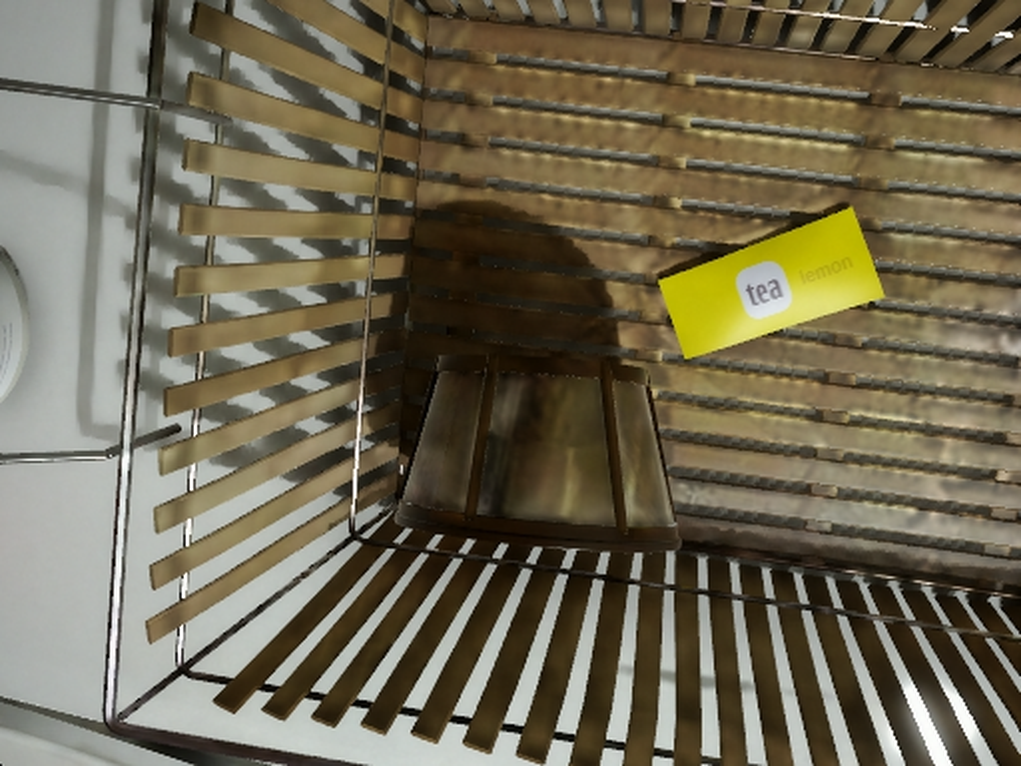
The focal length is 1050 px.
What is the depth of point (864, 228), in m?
0.336
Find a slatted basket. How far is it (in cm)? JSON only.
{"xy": [653, 260], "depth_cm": 34.3}
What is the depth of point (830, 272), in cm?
33.3
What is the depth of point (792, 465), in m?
0.352
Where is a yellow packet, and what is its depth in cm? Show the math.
Location: (706, 296)
Edge pixels: (672, 320), (868, 251)
Span in the image = sqrt((868 - 672)^2 + (320 - 251)^2) = 208 px
Physical span: about 6.5 cm
Distance from the camera = focal length * physical span / span in the image = 1050 * 6.5 / 208 = 32.8 cm
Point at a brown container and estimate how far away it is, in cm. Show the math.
Location: (543, 413)
Edge pixels: (412, 442), (665, 461)
Span in the image = sqrt((665 - 412)^2 + (461 - 442)^2) = 254 px
Physical span: about 7.5 cm
Distance from the camera = focal length * physical span / span in the image = 1050 * 7.5 / 254 = 31.0 cm
